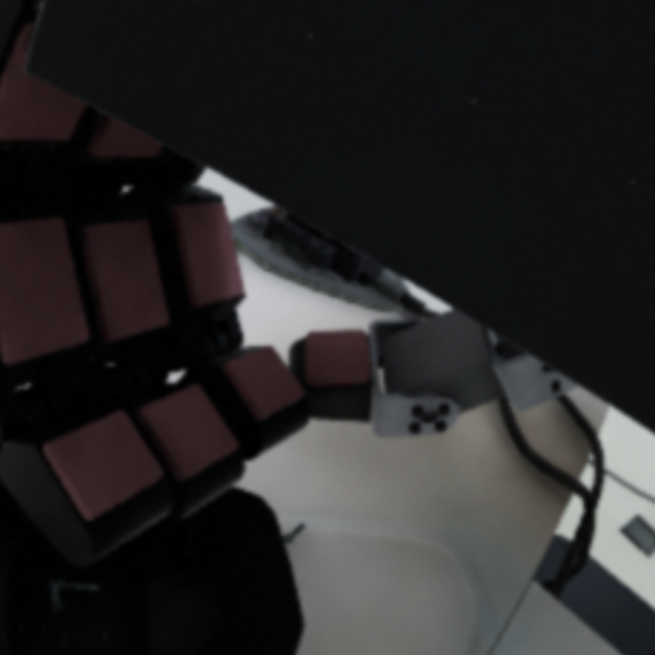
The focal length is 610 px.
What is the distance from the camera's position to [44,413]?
124mm

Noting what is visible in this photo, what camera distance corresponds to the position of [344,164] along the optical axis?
0.200ft

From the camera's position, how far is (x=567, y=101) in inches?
1.97

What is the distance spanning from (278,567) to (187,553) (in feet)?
0.10

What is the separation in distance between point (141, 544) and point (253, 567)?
41 mm

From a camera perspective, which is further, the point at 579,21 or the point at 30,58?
the point at 30,58

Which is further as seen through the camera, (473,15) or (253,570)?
(253,570)

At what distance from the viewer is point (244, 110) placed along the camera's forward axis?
0.07m

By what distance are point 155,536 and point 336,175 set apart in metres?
0.18

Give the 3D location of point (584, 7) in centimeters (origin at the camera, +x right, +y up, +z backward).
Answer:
(2.5, 2.7, -4.7)

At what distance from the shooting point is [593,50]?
4.8 centimetres

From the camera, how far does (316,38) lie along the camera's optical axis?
0.06 m

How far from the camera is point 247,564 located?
0.669 ft

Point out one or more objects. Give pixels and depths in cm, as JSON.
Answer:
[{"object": "black power cord", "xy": [587, 530], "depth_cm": 34.7}]

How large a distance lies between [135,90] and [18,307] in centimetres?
6.4

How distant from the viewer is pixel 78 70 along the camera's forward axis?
74 mm

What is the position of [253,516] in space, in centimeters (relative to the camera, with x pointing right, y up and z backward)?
(-2.5, -6.8, -21.2)

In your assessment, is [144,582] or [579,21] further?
[144,582]
